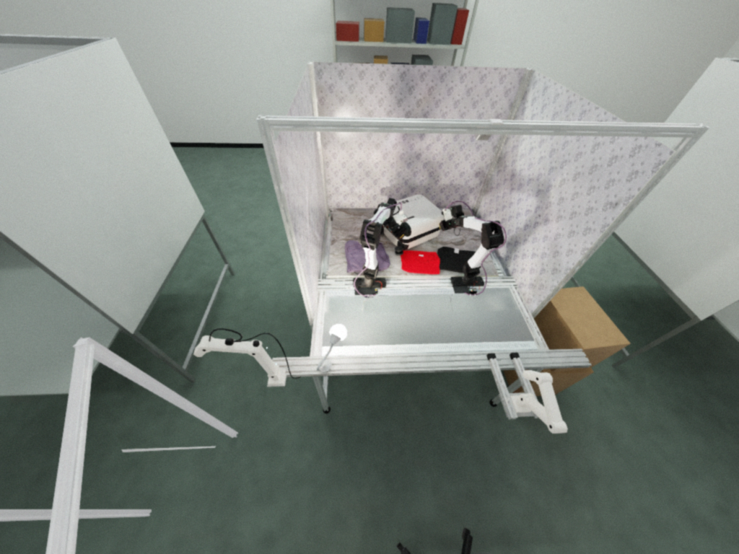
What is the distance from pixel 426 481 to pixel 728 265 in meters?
2.10

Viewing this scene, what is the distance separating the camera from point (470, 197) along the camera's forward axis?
7.031 ft

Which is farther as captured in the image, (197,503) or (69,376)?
(197,503)

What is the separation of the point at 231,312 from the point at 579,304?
261.6 centimetres

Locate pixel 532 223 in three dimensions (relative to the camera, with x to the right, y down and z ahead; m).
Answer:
(0.935, -0.308, 1.545)

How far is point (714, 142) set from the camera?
154.3cm

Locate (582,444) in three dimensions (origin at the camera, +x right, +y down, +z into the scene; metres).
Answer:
(1.434, 1.128, 1.816)

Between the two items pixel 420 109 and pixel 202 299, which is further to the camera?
pixel 202 299

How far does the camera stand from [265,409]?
1895mm

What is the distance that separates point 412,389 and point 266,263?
187.1 centimetres

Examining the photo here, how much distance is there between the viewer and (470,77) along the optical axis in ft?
5.05

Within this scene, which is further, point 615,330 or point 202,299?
point 202,299

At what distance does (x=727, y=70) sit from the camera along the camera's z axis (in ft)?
4.87

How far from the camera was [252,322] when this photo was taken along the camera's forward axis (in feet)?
7.68

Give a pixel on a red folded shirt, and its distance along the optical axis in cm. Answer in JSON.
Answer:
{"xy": [408, 258], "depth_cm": 179.2}

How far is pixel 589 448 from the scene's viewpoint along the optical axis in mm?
1804

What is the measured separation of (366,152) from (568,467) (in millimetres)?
2439

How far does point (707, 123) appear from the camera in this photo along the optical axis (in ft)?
5.15
